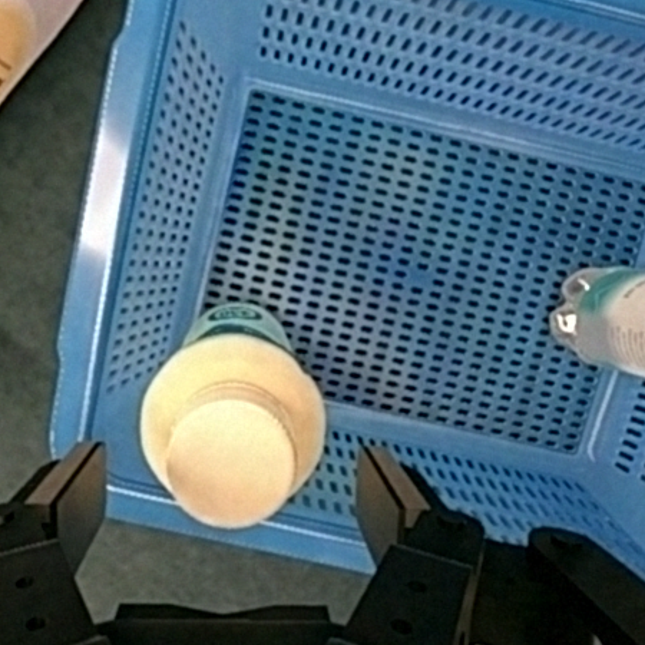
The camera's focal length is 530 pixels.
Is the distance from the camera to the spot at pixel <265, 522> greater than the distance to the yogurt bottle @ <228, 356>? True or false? True
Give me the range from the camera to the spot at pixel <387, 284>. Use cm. About 33 centimeters
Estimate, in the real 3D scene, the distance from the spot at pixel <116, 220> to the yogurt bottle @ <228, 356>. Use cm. About 8 centimeters
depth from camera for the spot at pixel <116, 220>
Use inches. About 8 inches
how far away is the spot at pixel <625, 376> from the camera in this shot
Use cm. About 36 centimeters
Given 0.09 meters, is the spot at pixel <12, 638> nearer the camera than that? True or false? True
